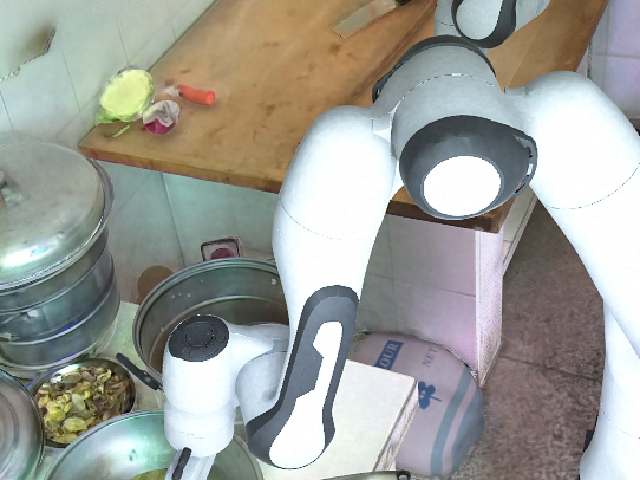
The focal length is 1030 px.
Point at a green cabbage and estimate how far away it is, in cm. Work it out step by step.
Pixel: (135, 99)
Edges: (101, 95), (154, 95)
Apparent span = 154 − 101 = 53 px
Actual span ≈ 11.4 cm
Depth = focal length × actual span / apparent span = 1030 × 11.4 / 53 = 221.5 cm
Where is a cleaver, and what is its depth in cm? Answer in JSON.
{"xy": [352, 27], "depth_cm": 234.2}
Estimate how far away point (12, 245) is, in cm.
160.3
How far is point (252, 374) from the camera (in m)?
1.192
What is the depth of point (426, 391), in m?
2.326
